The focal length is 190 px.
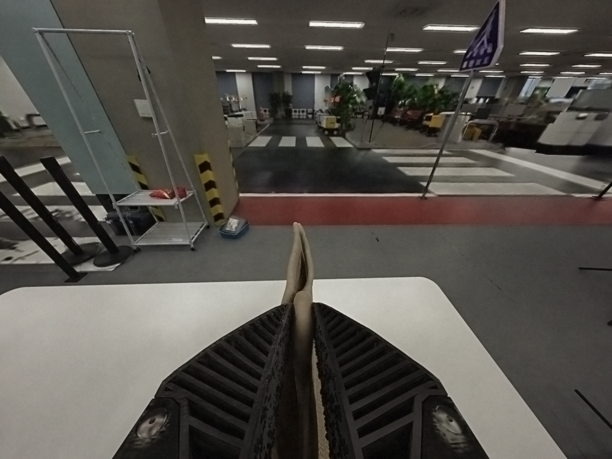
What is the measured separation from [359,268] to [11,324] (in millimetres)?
1694

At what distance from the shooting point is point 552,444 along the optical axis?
0.977 ft

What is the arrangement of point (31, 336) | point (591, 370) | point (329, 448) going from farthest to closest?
point (591, 370)
point (31, 336)
point (329, 448)

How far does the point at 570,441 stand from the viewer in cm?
83.4

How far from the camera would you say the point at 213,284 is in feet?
1.78

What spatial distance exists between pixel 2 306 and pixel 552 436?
2028 mm

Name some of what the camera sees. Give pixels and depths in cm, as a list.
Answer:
- rack (186, 229): 174.8 cm

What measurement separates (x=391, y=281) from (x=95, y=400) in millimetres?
675

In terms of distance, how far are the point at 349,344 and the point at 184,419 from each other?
46mm

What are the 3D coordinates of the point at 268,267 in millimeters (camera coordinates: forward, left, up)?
(1689, 328, -332)

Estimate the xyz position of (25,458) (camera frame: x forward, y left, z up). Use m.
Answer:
(0.281, 0.413, -0.337)

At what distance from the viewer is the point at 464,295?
1.46m

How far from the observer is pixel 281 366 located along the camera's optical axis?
70 millimetres

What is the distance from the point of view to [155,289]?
52.8cm

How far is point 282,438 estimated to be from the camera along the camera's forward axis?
0.08 metres

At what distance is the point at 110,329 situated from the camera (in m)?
0.44

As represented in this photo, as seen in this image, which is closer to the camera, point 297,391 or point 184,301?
point 297,391
